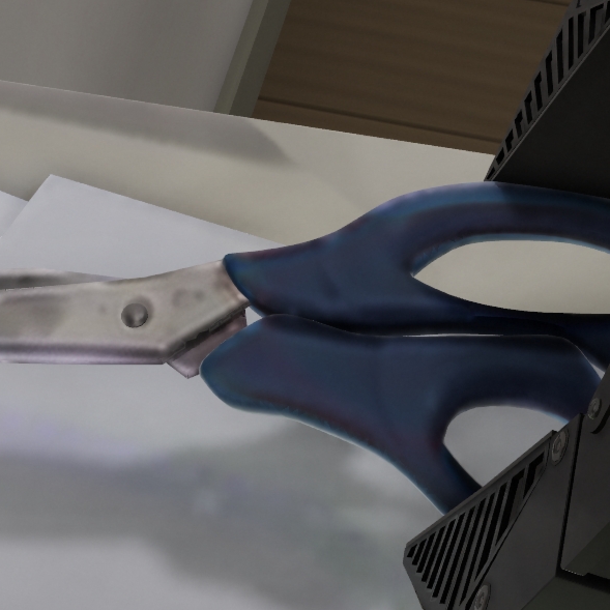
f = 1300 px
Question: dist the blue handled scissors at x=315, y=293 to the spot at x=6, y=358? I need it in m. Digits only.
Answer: 0.064

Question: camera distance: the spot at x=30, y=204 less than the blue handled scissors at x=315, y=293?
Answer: No.

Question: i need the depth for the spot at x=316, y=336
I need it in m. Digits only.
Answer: 0.259

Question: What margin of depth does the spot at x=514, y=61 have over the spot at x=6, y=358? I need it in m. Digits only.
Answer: 1.112

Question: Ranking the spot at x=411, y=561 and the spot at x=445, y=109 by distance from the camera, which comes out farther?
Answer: spot at x=445, y=109

